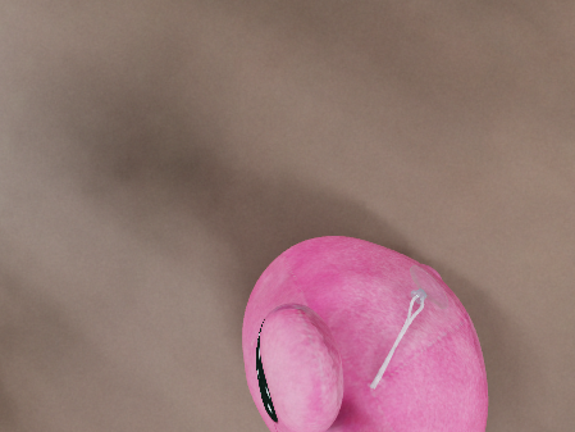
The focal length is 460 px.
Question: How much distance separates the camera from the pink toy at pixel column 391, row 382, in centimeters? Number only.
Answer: 21.1

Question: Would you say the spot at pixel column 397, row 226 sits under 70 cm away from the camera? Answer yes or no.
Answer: Yes

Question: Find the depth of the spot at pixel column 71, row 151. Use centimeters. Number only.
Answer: 40.2

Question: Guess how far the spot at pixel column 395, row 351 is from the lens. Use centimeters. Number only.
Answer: 21.8

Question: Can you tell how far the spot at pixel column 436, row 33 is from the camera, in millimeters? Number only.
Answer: 383

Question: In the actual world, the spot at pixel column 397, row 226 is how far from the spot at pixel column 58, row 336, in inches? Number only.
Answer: 12.5

